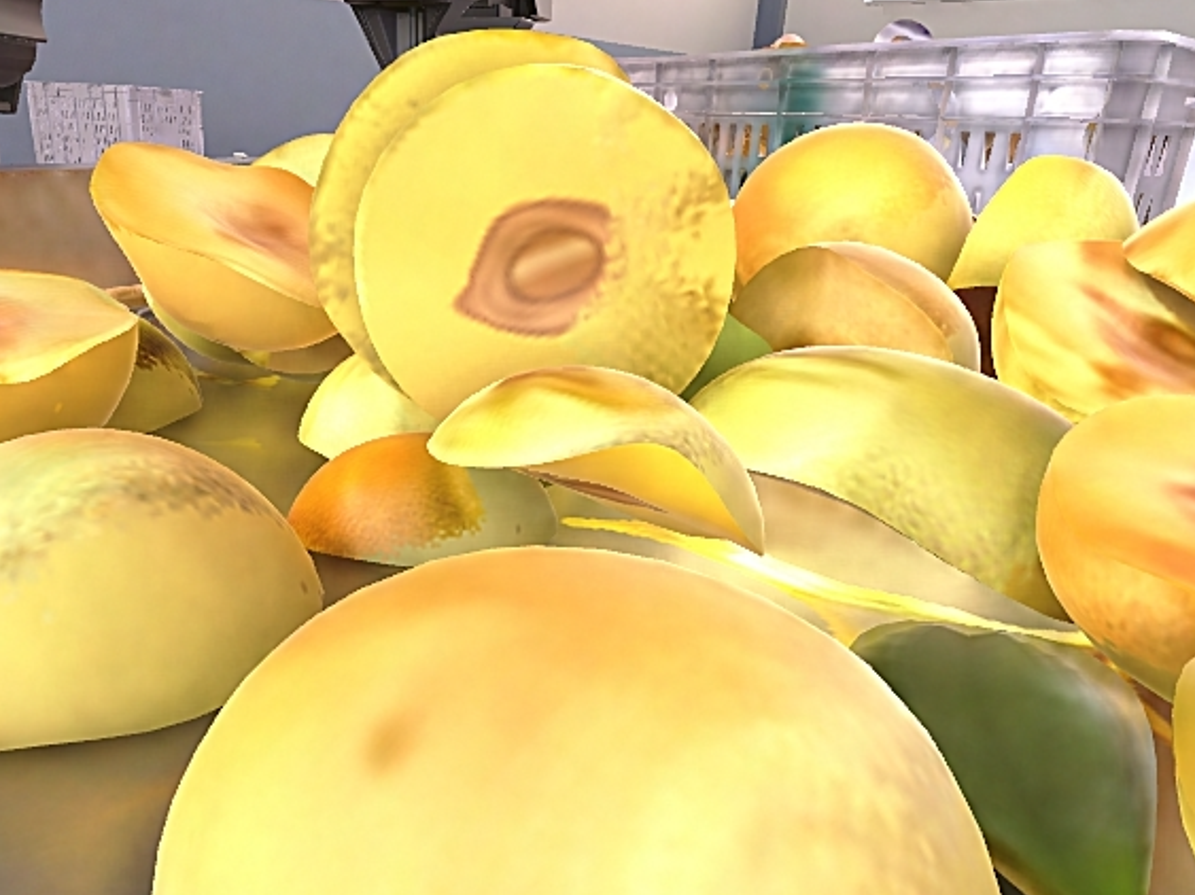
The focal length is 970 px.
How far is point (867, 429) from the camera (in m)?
0.160
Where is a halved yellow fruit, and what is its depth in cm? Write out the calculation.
Pixel: (642, 251)
Opposite edges: (354, 257), (731, 214)
Size in pixels = √((731 - 354)² + (257 - 214)²) = 379 px
True size ≈ 6.6 cm
Depth = focal length · true size / size in pixels = 970 · 6.6 / 379 = 16.9 cm
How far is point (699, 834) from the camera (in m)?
0.063
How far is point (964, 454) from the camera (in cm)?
15.7
